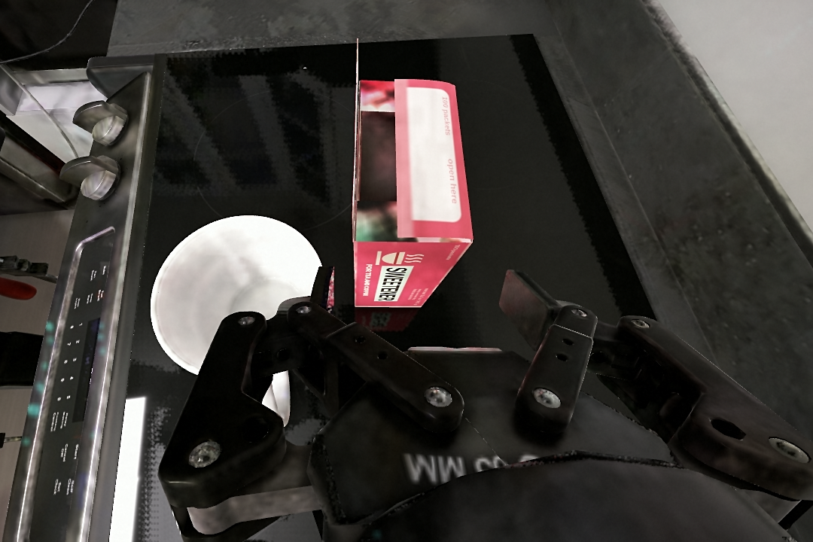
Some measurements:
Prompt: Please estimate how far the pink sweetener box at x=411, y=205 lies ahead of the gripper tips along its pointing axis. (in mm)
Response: The pink sweetener box at x=411, y=205: 28mm.

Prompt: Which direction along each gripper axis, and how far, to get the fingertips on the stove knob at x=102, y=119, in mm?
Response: The fingertips need to go 334mm left, 75mm up and 280mm forward.

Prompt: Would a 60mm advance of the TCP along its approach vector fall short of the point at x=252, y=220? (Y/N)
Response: Y

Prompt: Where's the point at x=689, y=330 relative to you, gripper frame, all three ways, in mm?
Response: Roughly 307mm right, 120mm down and 105mm forward.

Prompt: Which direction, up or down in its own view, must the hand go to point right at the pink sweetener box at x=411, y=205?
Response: That's a move up.

